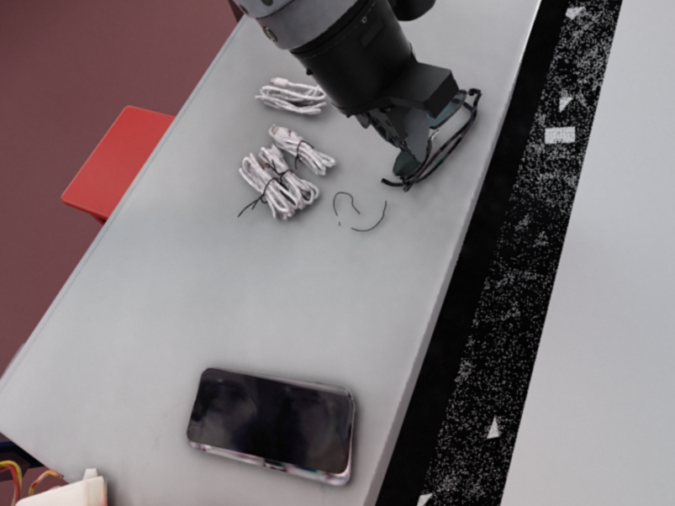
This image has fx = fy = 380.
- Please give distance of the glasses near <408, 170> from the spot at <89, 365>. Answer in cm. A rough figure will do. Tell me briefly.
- Roughly 39cm in a straight line.
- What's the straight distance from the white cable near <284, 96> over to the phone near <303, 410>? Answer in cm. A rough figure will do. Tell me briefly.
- Straight line: 36cm.
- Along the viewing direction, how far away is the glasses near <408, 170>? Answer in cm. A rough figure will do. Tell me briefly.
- Close to 39cm.
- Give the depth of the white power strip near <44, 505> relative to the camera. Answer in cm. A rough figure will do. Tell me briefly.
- Approximately 30cm.
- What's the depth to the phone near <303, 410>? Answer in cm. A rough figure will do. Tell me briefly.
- That's 32cm.
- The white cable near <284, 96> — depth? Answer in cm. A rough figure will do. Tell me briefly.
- Somewhere near 47cm.
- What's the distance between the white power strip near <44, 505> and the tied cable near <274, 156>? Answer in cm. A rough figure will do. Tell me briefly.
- My estimate is 38cm.
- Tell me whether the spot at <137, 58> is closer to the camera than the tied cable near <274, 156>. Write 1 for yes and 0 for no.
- 0
